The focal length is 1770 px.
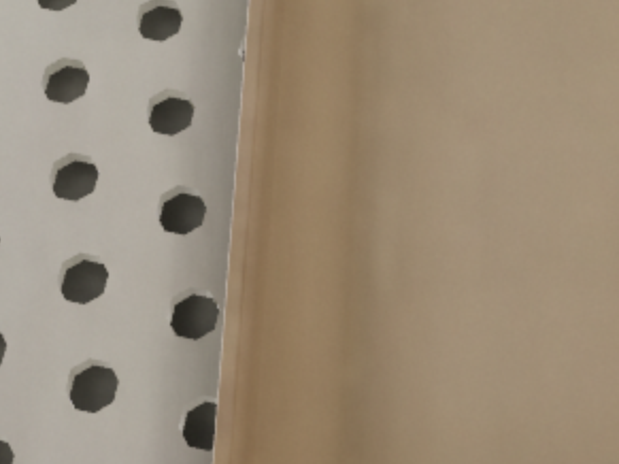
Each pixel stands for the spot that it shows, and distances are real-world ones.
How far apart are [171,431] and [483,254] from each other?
3.1cm

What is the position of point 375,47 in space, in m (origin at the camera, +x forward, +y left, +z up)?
(0.168, -0.006, 0.017)

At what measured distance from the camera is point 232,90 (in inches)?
6.70

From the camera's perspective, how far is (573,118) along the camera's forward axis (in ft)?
0.534

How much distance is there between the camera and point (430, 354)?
0.505ft

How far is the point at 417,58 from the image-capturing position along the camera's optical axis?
0.167 metres

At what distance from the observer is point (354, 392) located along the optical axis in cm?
15.3

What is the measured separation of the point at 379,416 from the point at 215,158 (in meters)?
0.031

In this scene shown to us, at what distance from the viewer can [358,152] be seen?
16.3 cm

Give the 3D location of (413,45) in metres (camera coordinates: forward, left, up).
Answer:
(0.168, -0.010, 0.018)

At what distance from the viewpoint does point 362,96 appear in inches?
6.50

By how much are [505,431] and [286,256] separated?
0.024 m

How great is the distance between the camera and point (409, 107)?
16.5 cm

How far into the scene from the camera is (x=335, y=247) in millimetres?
157

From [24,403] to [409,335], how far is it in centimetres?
3.4

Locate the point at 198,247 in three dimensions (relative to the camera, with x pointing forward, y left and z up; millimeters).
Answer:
(163, 10, -1)
